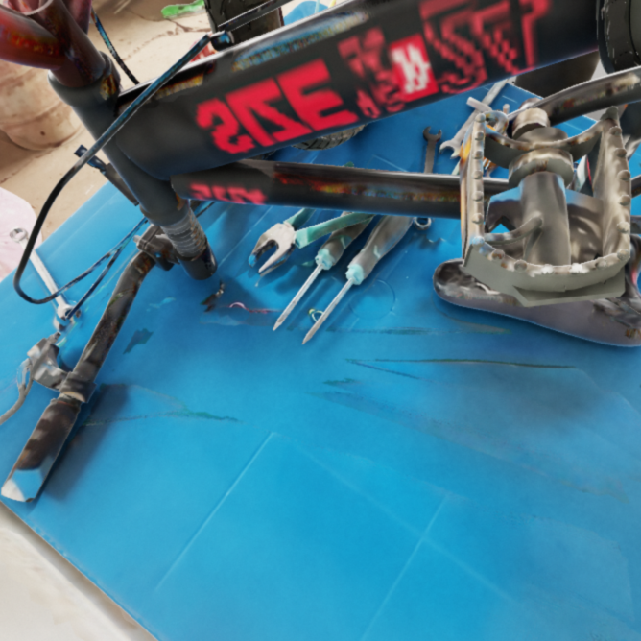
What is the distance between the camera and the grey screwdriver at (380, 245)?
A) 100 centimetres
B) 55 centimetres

B

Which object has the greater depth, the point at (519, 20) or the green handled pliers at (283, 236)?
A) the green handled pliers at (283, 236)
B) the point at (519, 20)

A

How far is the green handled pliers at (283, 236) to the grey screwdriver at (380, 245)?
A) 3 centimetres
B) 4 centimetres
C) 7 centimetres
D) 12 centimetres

D

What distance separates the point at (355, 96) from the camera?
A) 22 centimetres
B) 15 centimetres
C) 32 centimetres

C

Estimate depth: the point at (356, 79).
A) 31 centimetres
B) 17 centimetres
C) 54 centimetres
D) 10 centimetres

A

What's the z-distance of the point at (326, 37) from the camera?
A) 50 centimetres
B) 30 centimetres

B

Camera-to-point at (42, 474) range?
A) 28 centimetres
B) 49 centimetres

B

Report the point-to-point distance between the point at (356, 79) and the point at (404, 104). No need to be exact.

4 centimetres

